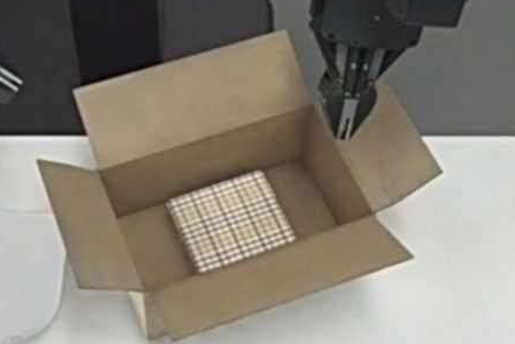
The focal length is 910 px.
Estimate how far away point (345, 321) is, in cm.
85.9
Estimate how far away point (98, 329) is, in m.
0.848
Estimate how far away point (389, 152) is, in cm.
82.4
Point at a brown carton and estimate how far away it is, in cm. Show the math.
Position in the image: (175, 111)
Edges: (62, 236), (411, 120)
Size in the image = √((411 − 62)² + (236 − 120)²) = 368 px
Real size ≈ 33.1 cm
Distance from the camera = focal length × real size ÷ size in the image = 910 × 33.1 ÷ 368 = 81.9 cm
